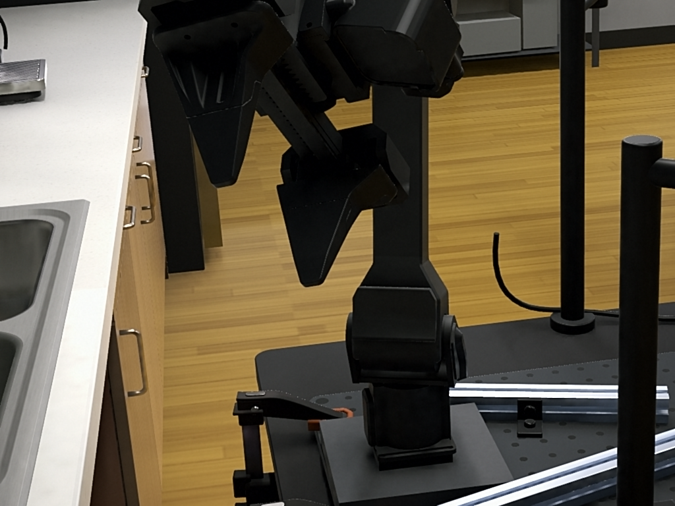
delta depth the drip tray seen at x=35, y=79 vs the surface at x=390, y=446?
1267 mm
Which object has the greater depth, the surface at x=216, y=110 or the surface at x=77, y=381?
the surface at x=77, y=381
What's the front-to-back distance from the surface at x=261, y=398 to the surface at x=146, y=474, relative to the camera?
972 mm
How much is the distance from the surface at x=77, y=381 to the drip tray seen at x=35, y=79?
1261 mm
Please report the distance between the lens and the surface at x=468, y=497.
954 mm
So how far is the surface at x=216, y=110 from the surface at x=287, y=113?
78 mm
